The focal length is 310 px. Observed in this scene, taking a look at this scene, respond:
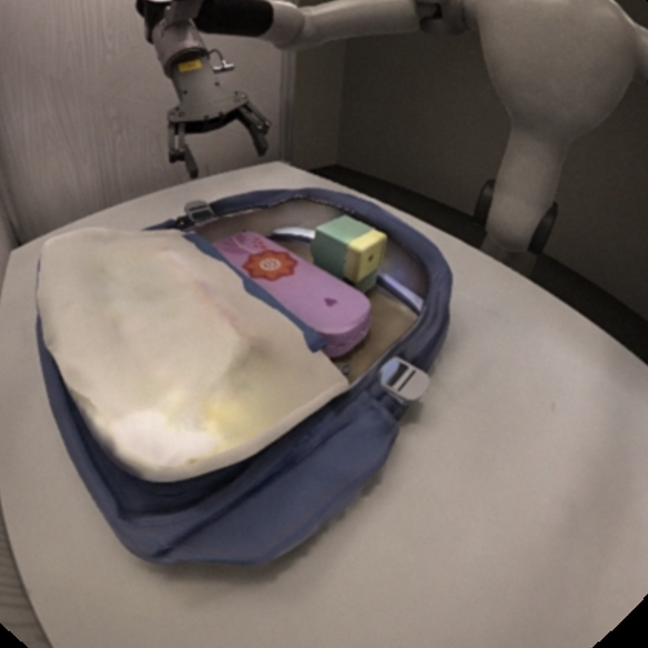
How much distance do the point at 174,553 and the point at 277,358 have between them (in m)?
0.142

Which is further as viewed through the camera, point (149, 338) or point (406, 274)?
point (406, 274)

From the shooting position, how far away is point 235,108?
0.252 meters

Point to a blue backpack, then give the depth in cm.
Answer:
(158,366), 16.7 cm

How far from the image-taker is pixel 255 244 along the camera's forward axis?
37.1 cm

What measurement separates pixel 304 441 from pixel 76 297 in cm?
18.8

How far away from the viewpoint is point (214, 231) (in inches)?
15.78

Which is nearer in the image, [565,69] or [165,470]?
[165,470]

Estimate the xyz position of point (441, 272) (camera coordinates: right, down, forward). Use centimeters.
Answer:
(12.6, -5.3, 31.2)

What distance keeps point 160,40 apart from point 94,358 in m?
0.350

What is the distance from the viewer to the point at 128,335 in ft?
0.579

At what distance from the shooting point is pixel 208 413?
0.149 meters

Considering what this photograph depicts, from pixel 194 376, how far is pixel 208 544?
3.98 inches

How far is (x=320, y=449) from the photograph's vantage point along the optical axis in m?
0.195

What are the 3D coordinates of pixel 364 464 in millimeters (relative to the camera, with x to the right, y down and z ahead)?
(29, 98, 201)

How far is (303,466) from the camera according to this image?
7.25 inches

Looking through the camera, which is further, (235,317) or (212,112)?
(212,112)

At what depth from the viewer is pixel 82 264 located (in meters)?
0.193
